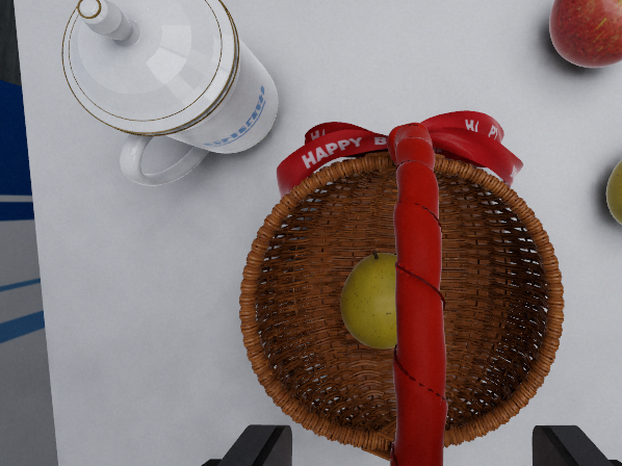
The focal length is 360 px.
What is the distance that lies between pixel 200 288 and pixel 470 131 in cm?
23.8

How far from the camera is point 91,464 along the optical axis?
342mm

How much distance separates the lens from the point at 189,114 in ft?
0.67

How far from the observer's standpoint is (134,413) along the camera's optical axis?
333mm

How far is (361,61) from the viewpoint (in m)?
0.28

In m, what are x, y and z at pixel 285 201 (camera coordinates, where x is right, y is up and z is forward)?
(-0.010, 0.018, 0.201)

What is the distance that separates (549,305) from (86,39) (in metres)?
0.27

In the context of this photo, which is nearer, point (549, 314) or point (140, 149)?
point (549, 314)

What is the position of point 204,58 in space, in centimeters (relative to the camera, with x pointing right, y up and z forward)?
(-5.1, 9.0, 19.5)

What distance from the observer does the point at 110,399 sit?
337 mm

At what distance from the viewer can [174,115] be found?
0.20m

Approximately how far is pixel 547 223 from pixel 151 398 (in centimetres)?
33.6

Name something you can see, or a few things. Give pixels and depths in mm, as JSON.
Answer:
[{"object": "white mug", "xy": [244, 108], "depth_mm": 240}, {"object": "white lid", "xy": [112, 65], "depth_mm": 197}, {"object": "red apple", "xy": [615, 29], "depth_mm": 180}, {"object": "brown wicker basket", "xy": [444, 217], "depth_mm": 254}]

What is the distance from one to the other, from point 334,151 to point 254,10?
0.18m

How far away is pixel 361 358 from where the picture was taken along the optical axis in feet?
0.88

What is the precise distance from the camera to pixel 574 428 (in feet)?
0.18

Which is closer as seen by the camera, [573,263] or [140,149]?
[140,149]

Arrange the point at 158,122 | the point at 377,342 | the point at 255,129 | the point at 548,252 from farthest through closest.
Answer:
the point at 255,129 > the point at 377,342 > the point at 158,122 > the point at 548,252
